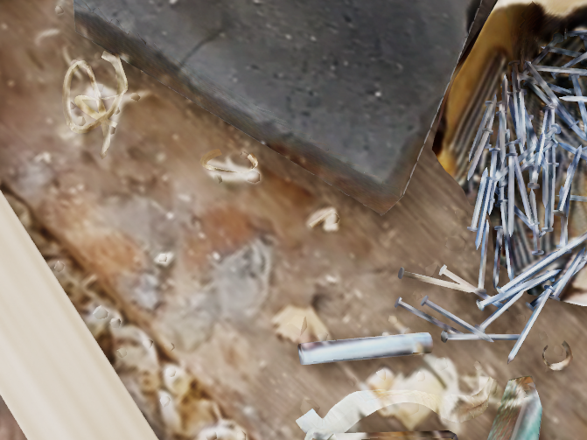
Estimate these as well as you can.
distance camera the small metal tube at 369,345 Roughly 0.27m.
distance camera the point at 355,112 Roughly 0.28m.
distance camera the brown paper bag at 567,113 Roughly 0.31m.
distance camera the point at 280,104 Roughly 0.27m.
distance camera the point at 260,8 Roughly 0.28m.
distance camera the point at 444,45 Roughly 0.29m.
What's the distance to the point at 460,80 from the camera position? Around 0.30m.
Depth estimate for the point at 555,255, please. I'd estimate 0.29m.
